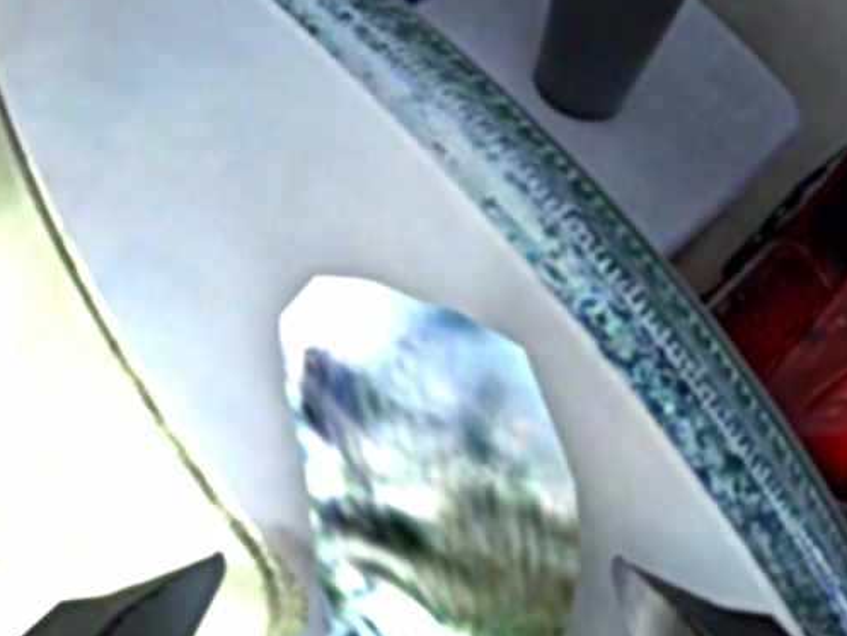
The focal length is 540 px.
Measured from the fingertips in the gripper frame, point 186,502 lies 0.055 m left, 0.002 m up and 0.021 m forward.
